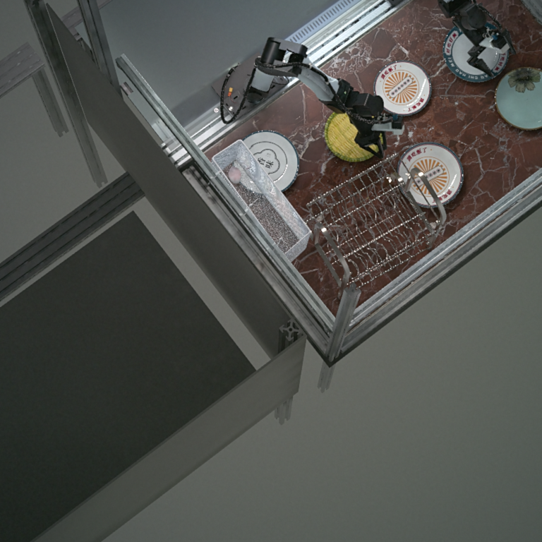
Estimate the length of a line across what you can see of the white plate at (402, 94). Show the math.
True size ≈ 17.7 cm
Opposite edges: (387, 64), (419, 111)
Size in pixels = √((419 − 387)² + (111 − 64)²) = 57 px
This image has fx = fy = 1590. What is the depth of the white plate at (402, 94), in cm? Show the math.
Depth = focal length × true size ÷ size in pixels = 1590 × 17.7 ÷ 57 = 493.7 cm
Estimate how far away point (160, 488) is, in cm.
449.3
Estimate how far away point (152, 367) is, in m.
4.682
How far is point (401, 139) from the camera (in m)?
4.835
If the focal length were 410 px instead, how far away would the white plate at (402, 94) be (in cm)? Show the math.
Depth = focal length × true size ÷ size in pixels = 410 × 17.7 ÷ 57 = 127.3 cm
